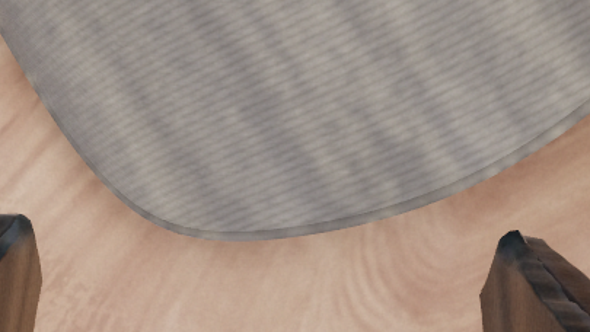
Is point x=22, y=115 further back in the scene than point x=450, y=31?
yep
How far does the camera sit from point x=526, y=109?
around 24.9 centimeters
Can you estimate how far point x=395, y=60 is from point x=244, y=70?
around 3.1 centimeters
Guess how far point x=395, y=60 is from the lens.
around 25.2 centimeters
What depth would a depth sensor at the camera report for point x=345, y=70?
around 25.4 centimeters
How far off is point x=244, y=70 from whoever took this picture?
around 26.3 centimeters
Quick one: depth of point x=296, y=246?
around 30.1 centimeters
